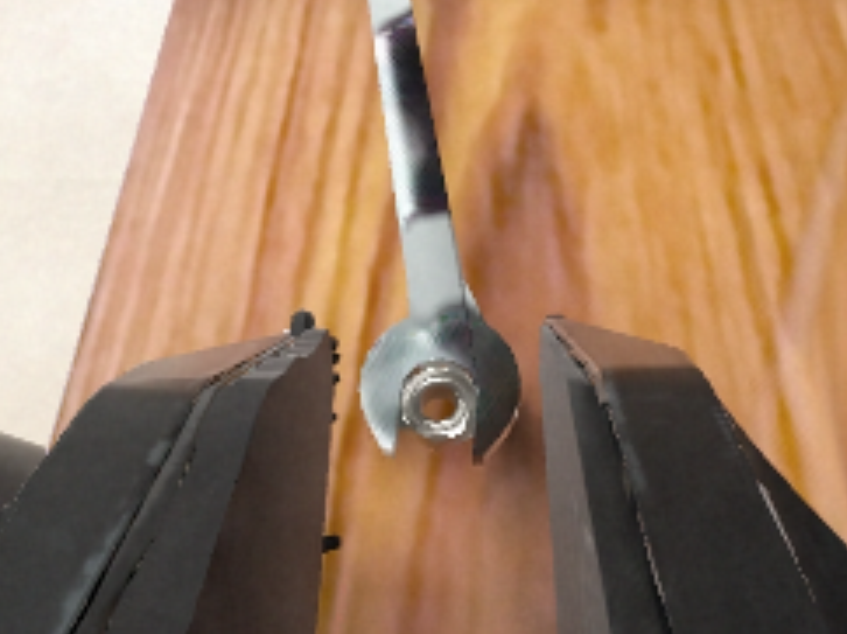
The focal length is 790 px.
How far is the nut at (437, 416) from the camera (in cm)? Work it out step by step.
Physical size ~ 1.0 cm
Opposite edges: (434, 451), (442, 364)
Apparent size = sqrt((442 - 434)**2 + (451 - 364)**2) = 87 px
Depth = focal length * physical size / apparent size = 790 * 1.0 / 87 = 9.1 cm
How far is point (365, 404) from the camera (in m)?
0.092
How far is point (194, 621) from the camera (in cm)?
3.3
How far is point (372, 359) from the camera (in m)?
0.095
